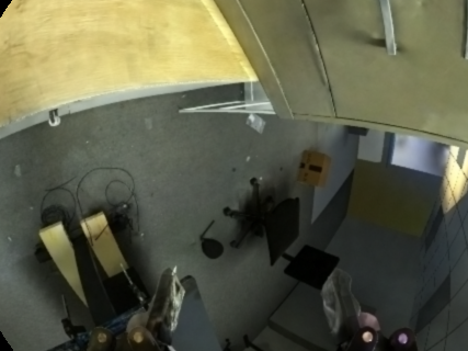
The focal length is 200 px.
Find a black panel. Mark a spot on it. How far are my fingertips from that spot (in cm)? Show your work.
Where the fingertips would meet: pixel (252, 263), depth ≈ 11.5 cm
Black panel: pixel (314, 265), depth ≈ 159.2 cm
Forward = object depth − fingertip depth = 159.2 − 11.5 = 147.7 cm
Right of the fingertips ≈ 52.4 cm
Down from the fingertips ≈ 73.4 cm
Total distance = √(forward² + right² + down²) = √(147.7² + 52.4² + 73.4²) = 173.1 cm
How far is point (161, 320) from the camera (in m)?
0.07
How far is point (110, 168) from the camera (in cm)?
89.7
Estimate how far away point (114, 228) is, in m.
0.89
